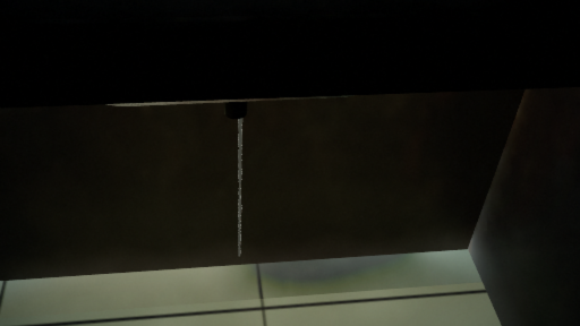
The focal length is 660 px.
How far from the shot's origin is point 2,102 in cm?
62.1

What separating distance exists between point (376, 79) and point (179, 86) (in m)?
0.197

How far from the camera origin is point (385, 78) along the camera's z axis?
663mm

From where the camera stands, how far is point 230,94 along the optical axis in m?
0.650

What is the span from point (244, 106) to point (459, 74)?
0.370 m

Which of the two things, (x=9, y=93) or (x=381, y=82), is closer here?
(x=9, y=93)

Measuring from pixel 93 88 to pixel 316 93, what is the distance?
21.8 cm

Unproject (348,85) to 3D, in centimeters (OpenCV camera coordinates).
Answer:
(5.9, -7.8, 66.2)

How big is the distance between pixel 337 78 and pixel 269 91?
0.069 m

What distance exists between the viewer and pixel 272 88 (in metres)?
0.652

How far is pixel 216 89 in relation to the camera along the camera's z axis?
64.4 centimetres

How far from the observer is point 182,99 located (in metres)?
0.647

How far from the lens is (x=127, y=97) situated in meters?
0.637

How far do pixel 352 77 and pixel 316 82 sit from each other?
1.45 inches

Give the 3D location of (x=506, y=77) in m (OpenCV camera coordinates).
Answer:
(0.226, -0.089, 0.683)

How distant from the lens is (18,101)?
0.622 meters

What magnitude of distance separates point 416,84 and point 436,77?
22mm

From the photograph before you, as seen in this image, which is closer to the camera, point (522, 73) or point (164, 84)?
point (164, 84)

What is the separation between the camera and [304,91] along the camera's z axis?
0.660 meters

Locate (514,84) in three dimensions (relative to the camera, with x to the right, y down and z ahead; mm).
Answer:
(237, -83, 692)
